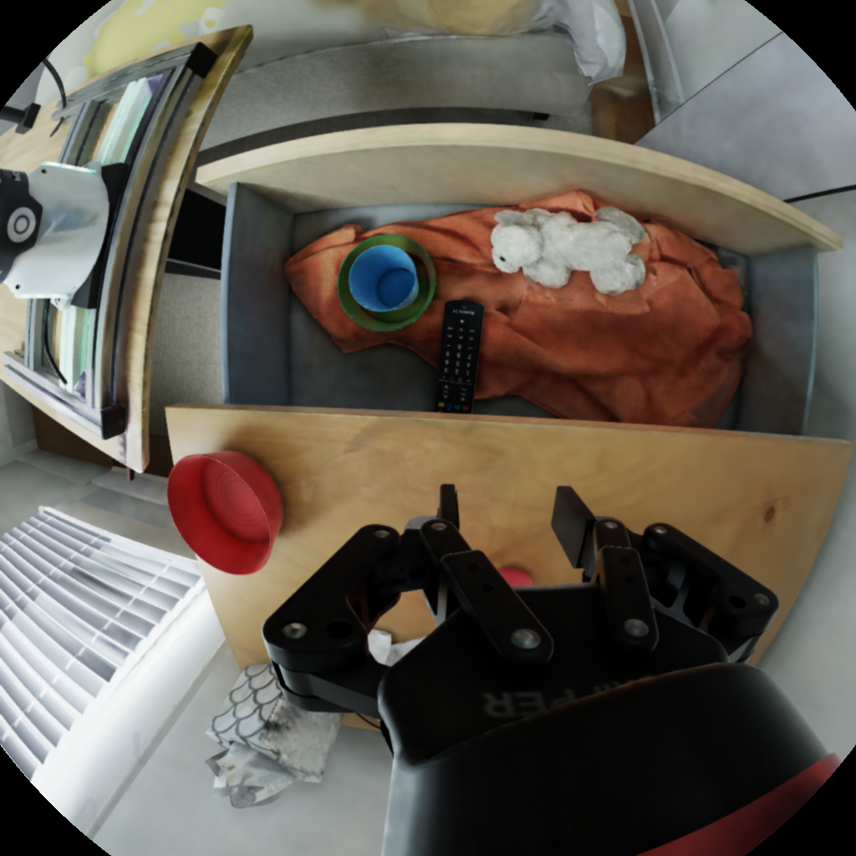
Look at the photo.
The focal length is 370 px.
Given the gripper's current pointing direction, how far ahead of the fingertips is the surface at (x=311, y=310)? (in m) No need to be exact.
~0.34 metres
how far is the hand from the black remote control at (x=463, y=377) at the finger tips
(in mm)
~313 millimetres
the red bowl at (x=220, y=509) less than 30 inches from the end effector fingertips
yes
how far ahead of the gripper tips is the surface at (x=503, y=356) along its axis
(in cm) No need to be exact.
~31 centimetres
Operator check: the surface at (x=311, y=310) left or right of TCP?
left
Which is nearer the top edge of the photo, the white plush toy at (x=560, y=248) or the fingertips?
the white plush toy at (x=560, y=248)
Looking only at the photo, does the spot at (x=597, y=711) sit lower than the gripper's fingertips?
yes
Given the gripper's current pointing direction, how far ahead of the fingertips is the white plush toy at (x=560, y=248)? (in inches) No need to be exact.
~10 inches
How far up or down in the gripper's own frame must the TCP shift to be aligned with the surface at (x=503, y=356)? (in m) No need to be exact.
up 0.05 metres
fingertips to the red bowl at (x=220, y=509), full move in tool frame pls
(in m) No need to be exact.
left 0.26 metres; down 0.09 metres; forward 0.14 metres
